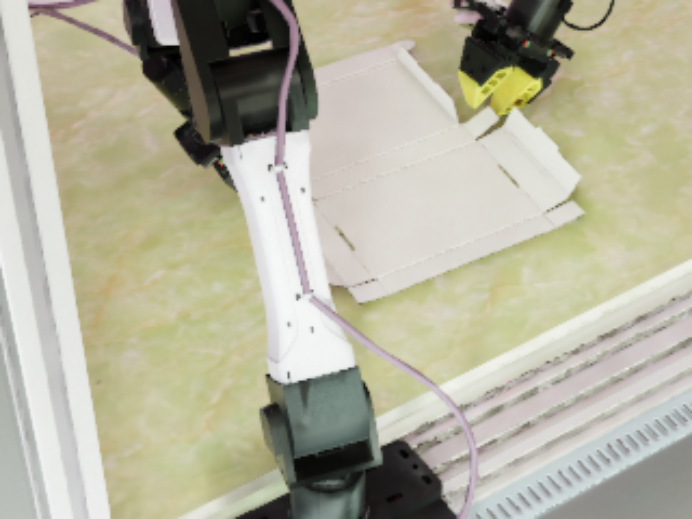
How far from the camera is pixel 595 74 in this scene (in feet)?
6.542

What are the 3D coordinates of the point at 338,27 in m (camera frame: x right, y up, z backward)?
(-0.008, 0.261, -2.054)

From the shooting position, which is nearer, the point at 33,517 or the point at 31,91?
the point at 31,91

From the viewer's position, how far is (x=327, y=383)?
56.73 inches

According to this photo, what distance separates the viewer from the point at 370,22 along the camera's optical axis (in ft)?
6.757

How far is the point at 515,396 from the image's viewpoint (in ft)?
5.446

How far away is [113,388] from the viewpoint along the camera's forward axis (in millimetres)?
1665

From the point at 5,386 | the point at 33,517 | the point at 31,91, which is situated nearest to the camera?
the point at 31,91

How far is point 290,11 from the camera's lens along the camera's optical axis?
55.66 inches

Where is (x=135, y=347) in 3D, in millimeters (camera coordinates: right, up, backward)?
(-199, -83, -1702)

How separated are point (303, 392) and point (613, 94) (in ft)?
2.255

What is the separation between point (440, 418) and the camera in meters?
1.672

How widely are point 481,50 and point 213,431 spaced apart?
1.704 feet

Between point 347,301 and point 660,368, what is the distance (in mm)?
307

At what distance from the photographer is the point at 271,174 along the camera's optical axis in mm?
1416

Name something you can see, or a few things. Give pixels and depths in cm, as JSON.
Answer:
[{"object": "unfolded white box", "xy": [386, 182], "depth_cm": 186.4}]

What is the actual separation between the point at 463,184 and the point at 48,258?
3.748 feet
